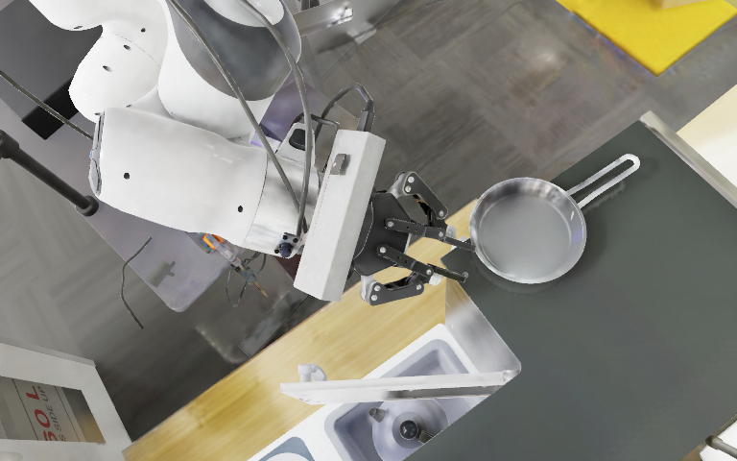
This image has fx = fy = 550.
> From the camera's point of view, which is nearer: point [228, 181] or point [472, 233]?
point [228, 181]
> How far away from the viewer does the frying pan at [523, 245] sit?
0.625 metres
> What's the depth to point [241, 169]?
0.448 metres
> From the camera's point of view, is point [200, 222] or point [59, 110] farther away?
point [59, 110]
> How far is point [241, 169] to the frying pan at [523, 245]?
0.335 metres
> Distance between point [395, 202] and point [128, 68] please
0.586 metres
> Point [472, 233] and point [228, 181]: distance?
0.286 metres
